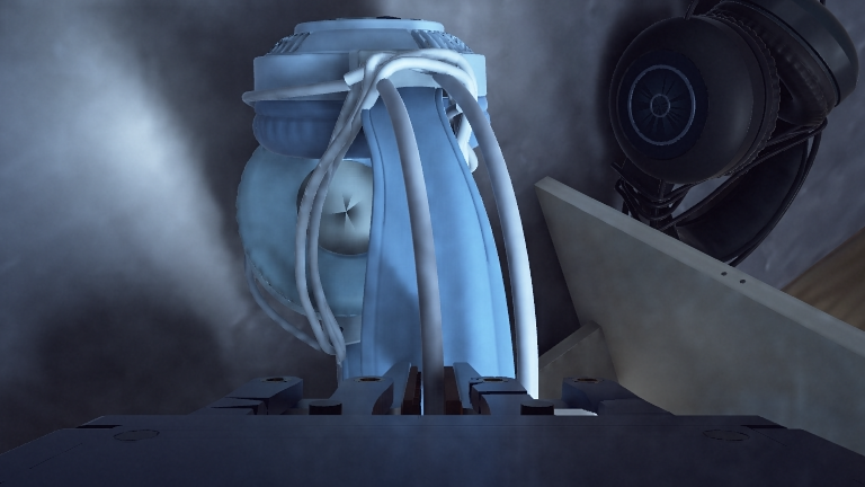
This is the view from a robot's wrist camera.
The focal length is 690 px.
Input: Distance of the black headphones @ <670, 105> from the gripper fingertips?
Output: ~31.2 centimetres
